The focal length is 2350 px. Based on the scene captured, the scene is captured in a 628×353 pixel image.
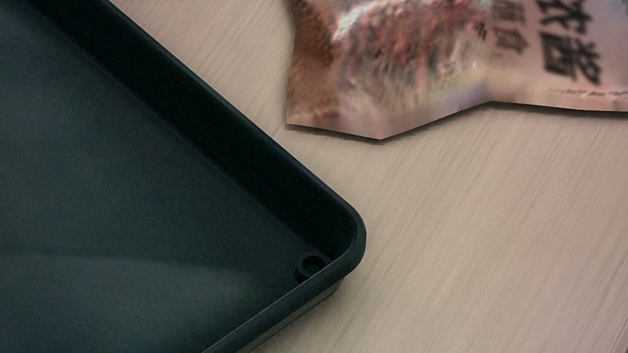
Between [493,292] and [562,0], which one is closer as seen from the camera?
[493,292]

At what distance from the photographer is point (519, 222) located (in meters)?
0.928

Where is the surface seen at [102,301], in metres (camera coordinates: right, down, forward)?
(-0.080, 0.047, 0.889)

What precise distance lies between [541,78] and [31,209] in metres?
0.216

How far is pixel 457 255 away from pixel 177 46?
158mm

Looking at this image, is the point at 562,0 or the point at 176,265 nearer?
the point at 176,265

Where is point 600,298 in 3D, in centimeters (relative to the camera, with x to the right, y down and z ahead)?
(11.0, 4.7, 90.4)

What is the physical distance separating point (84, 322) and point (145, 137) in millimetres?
96

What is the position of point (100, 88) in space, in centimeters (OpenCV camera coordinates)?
(-8.7, -3.6, 96.2)

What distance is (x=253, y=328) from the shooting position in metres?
0.852

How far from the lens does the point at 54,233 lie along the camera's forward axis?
910 millimetres

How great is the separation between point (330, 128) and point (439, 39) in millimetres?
61

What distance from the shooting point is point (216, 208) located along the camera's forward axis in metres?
0.921

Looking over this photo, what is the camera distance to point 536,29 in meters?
0.976

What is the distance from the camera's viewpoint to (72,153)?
0.938 m

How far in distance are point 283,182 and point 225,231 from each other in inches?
1.18

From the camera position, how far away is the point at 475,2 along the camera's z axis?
0.981m

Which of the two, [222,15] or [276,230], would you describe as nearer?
[276,230]

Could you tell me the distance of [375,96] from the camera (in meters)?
0.953

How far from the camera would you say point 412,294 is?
902 mm

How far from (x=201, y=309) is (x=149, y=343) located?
0.025 meters
